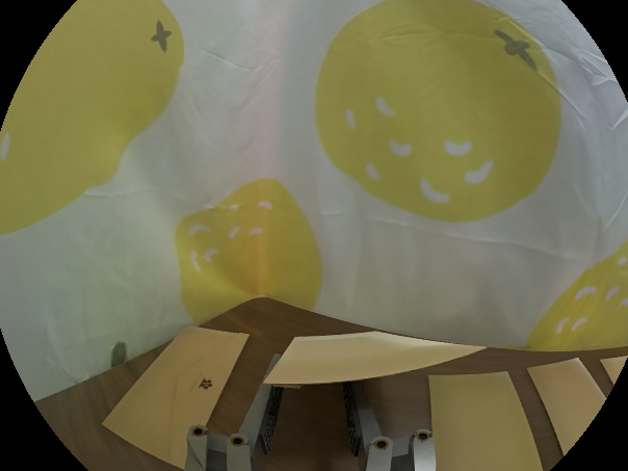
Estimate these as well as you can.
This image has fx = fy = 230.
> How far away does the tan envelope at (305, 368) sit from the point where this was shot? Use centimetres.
10.4 cm.
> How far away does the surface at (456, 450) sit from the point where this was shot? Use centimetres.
10.4 cm.
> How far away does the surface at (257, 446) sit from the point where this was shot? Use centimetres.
6.9 cm.
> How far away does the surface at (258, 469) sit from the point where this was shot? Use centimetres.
6.3 cm.
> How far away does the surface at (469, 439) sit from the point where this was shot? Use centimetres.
11.0 cm.
